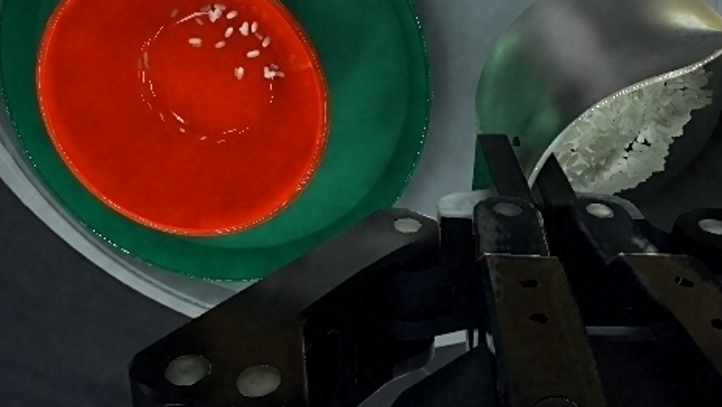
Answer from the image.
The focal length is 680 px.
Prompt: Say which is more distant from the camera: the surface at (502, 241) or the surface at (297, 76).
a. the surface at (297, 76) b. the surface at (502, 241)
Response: a.

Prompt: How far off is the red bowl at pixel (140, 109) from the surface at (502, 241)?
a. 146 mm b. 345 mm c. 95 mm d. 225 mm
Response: d.

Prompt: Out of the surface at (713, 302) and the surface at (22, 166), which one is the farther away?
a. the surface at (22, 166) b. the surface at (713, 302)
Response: a.

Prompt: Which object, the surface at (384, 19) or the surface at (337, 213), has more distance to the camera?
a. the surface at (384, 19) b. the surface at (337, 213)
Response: b.

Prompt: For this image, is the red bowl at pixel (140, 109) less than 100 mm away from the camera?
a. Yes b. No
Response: b.

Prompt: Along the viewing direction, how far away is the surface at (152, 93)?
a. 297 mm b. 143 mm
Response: a.

